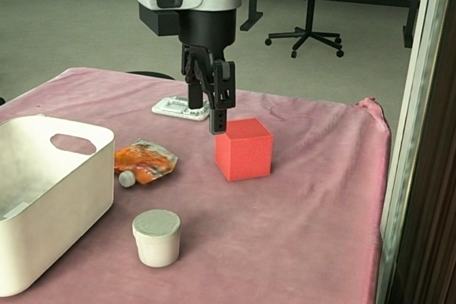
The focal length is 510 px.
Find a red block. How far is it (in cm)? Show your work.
Position in the image: (254, 143)
Edges: (240, 119), (247, 178)
Apparent size = √((247 − 240)² + (178 − 119)²) = 59 px
Physical size ≈ 9.6 cm
Distance from the camera = focal length × physical size ÷ apparent size = 510 × 9.6 ÷ 59 = 83.0 cm
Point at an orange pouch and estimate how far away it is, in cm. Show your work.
Position in the image: (149, 154)
Edges: (119, 150), (169, 172)
Apparent size = √((169 − 119)² + (172 − 150)²) = 55 px
Physical size ≈ 8.8 cm
Distance from the camera = focal length × physical size ÷ apparent size = 510 × 8.8 ÷ 55 = 81.6 cm
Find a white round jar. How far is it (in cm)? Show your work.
Position in the image: (154, 257)
Edges: (138, 253), (178, 250)
Apparent size = √((178 − 138)² + (253 − 250)²) = 40 px
Physical size ≈ 4.7 cm
Distance from the camera = focal length × physical size ÷ apparent size = 510 × 4.7 ÷ 40 = 59.9 cm
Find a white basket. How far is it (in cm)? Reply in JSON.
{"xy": [69, 198], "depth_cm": 59.2}
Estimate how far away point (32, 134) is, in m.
0.72
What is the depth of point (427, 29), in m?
0.53
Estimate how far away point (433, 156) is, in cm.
55.5
